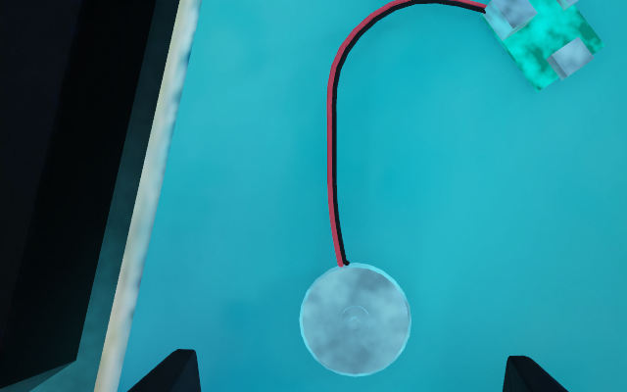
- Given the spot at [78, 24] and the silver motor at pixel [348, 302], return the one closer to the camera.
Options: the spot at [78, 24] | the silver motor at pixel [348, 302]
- the silver motor at pixel [348, 302]
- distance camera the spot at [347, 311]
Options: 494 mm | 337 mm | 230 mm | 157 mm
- 157 mm
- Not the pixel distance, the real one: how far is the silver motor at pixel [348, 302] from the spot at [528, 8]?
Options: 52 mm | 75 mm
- 75 mm
